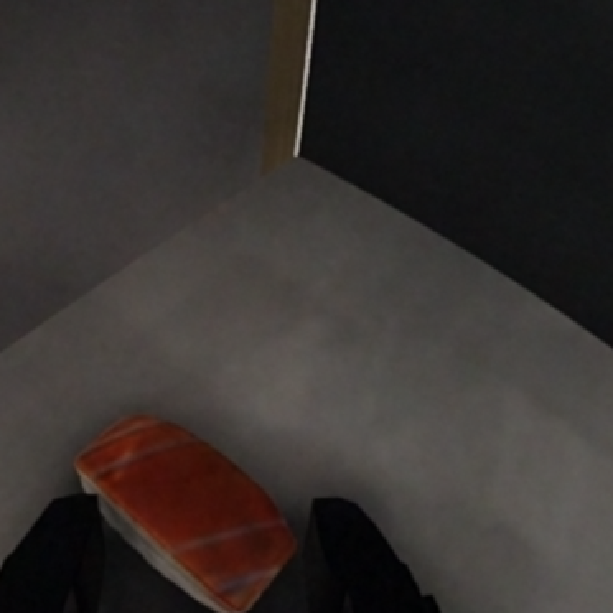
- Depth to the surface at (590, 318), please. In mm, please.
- 216 mm
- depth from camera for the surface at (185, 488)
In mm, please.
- 125 mm
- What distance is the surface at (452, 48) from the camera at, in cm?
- 19.0 cm
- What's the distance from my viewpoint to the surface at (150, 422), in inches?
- 5.6 in
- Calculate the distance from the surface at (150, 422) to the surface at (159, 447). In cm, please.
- 1.0 cm
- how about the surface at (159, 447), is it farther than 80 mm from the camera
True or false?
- true
